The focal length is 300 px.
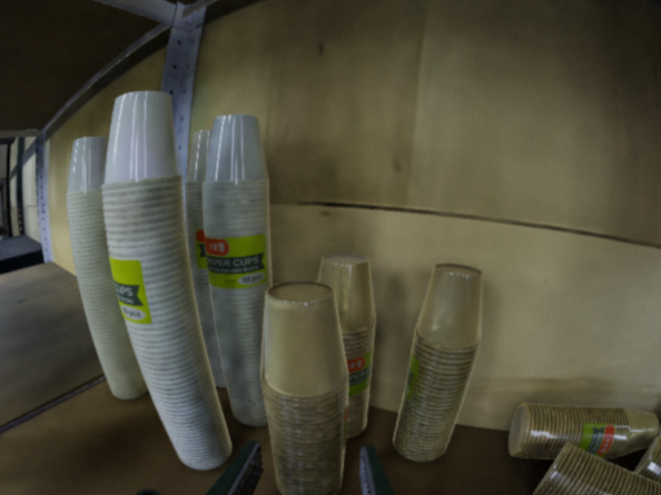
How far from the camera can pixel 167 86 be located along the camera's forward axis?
0.307 meters

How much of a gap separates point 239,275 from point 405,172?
15.2cm

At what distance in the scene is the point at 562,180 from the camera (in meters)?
0.178

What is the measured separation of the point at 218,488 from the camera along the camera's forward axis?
3.66 inches

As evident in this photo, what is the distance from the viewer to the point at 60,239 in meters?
0.657

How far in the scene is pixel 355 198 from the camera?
25.4 centimetres

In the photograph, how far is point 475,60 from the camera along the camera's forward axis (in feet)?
0.622

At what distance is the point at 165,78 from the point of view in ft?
0.986

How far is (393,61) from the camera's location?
0.715ft

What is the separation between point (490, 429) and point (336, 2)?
0.451 m

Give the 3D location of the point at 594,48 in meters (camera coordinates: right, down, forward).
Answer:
(0.221, -0.171, 0.138)

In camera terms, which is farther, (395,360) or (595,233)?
(395,360)

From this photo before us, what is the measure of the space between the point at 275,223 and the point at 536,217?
0.237 meters

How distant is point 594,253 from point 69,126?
41.40 inches

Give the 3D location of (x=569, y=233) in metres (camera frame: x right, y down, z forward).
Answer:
(0.188, -0.013, 0.182)

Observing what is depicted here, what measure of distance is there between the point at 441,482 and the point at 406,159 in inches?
10.55

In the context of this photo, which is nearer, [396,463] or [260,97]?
[396,463]

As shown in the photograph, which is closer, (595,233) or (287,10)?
(595,233)

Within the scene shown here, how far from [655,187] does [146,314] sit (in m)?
0.385

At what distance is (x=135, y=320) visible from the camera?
0.143 m

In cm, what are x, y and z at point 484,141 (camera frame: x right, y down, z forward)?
(12.0, -8.3, 20.1)
